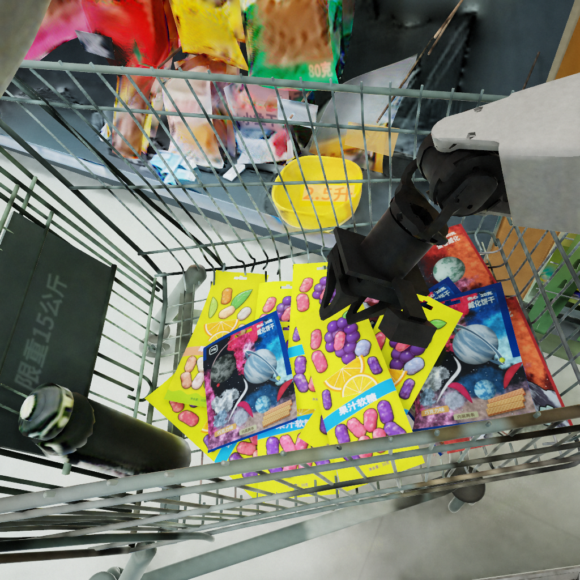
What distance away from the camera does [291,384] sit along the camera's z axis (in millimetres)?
587

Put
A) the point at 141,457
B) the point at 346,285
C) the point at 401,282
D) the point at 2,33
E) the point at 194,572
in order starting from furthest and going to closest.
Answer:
1. the point at 194,572
2. the point at 141,457
3. the point at 346,285
4. the point at 401,282
5. the point at 2,33

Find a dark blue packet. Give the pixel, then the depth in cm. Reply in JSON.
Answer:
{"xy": [244, 412], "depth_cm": 58.5}

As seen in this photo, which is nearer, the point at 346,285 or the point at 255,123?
the point at 346,285

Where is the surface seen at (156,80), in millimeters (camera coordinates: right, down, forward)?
(-334, -522, 1130)

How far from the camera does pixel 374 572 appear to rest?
872 millimetres

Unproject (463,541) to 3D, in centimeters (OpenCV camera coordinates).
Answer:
(33.8, 48.9, 88.2)

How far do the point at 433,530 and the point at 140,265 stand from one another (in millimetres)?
1045

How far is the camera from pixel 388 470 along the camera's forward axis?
0.49 meters

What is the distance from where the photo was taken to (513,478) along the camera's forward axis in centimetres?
93.0

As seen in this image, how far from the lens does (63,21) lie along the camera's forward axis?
108.1 centimetres

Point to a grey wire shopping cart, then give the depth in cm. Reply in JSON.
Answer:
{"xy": [62, 309], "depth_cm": 55.2}

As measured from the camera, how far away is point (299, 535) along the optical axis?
0.77m

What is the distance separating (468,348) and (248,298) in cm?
33.8

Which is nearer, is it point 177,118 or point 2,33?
point 2,33

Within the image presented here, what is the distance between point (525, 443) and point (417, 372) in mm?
595

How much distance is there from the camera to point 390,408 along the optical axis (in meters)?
0.52

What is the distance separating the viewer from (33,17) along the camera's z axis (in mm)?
115

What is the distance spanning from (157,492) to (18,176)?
5.852ft
